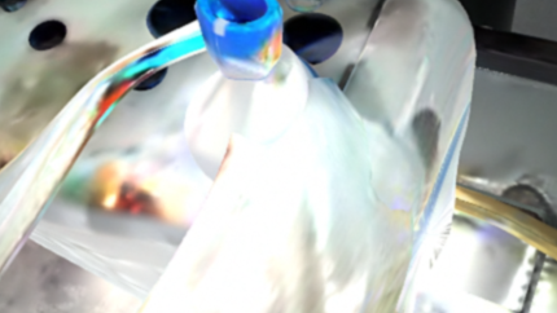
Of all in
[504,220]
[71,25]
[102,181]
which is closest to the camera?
[102,181]

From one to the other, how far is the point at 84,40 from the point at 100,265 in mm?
75

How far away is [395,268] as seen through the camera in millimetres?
138

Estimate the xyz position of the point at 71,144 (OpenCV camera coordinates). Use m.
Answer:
(-0.042, -0.002, 0.133)

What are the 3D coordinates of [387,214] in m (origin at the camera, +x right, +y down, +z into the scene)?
(0.022, 0.011, 0.137)

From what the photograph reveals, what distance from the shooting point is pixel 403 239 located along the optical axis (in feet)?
0.458

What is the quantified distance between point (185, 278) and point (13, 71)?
0.261 ft

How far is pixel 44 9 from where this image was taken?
0.180 metres

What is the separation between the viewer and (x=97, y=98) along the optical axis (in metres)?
0.132

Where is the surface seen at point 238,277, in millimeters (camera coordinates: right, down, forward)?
(-8, 23, 129)

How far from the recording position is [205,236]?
5.10 inches

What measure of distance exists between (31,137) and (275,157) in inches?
2.48

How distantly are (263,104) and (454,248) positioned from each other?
10.12 inches

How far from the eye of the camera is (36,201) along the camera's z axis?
0.436 ft

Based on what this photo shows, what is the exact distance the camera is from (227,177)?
132 mm

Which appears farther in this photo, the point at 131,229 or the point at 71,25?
the point at 71,25

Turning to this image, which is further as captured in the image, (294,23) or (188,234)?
(294,23)

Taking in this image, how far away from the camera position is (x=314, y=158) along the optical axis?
0.133 meters

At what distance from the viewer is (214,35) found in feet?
0.381

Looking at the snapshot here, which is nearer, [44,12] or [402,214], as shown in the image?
[402,214]

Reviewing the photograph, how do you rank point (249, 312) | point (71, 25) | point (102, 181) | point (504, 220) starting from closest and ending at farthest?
point (249, 312), point (102, 181), point (71, 25), point (504, 220)

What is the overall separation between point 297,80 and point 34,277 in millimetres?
317
